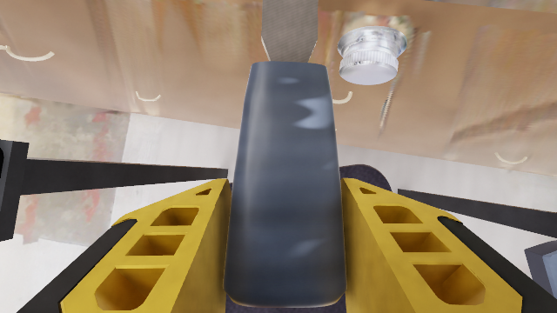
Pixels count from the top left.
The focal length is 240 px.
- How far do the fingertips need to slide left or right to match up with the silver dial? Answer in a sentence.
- For the fingers to line up with the silver dial, the hand should shift 0.096 m right.
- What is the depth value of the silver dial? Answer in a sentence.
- From the lens, the silver dial is about 0.247 m away.
